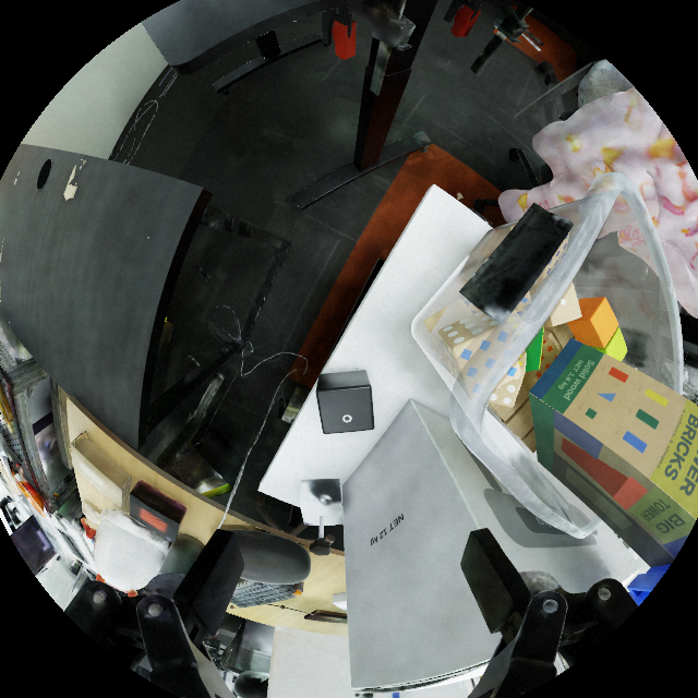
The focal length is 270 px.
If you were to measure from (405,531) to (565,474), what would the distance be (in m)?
0.26

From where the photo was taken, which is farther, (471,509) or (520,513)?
(520,513)

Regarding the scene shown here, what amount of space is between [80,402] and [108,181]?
452 millimetres

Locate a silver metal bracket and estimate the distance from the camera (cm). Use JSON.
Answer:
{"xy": [325, 500], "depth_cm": 42.8}

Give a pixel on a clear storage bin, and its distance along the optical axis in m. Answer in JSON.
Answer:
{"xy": [512, 298], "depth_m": 0.164}

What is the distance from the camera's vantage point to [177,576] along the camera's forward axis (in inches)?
1.92

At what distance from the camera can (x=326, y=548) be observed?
34.8 centimetres

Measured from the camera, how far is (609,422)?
0.16 meters

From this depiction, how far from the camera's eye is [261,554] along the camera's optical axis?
0.36m

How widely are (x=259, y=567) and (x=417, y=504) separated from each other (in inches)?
13.77

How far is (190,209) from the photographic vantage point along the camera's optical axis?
0.29 metres

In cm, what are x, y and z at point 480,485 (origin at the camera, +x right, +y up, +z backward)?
(15.4, -16.0, -25.8)

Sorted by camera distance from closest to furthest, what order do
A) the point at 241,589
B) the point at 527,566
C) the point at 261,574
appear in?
the point at 527,566 → the point at 261,574 → the point at 241,589

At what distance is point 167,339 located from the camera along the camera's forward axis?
1050 mm

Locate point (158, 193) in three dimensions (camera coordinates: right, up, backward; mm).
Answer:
(-278, 227, -273)

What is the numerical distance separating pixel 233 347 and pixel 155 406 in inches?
19.10

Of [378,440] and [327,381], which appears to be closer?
[327,381]

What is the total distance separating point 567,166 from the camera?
0.24 m

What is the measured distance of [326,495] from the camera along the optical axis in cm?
43.8
